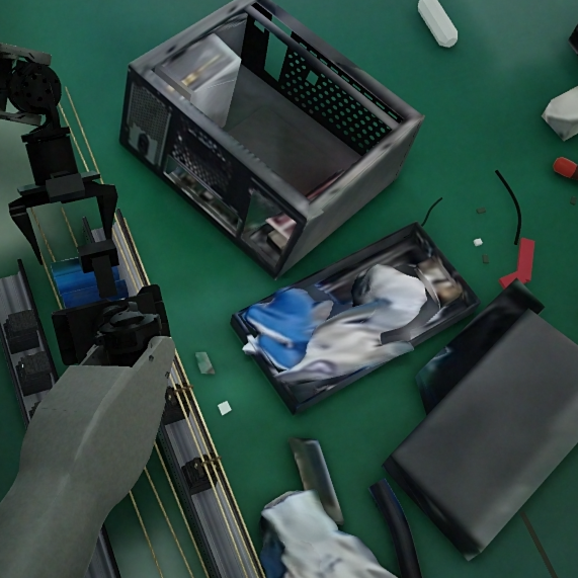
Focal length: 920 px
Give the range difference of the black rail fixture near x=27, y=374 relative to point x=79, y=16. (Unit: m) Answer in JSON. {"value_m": -0.40}
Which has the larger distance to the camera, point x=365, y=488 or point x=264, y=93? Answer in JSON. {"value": "point x=264, y=93"}
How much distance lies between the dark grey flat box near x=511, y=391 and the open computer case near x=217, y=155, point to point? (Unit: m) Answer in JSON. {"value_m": 0.54}
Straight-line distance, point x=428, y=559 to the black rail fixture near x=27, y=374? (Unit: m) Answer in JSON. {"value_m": 0.59}
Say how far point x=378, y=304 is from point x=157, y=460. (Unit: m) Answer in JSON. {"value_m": 0.40}
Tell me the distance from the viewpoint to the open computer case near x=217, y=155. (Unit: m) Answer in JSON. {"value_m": 1.33}
